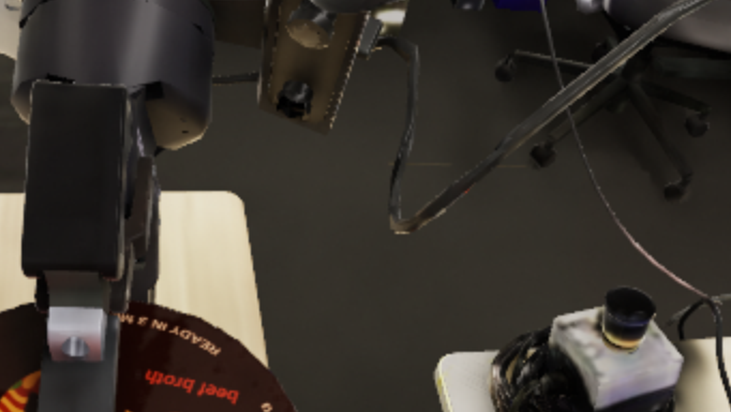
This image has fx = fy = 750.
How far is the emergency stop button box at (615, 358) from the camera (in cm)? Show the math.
Actual size ~ 10.6 cm
Edges: (544, 394), (664, 334)
Apparent size = sqrt((664 - 544)**2 + (394 - 334)**2) = 134 px
Distance = focal length * actual size / apparent size = 750 * 10.6 / 134 = 59.3 cm
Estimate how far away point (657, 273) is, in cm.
187.5
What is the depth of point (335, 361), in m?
1.526
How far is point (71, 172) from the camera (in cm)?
21.9
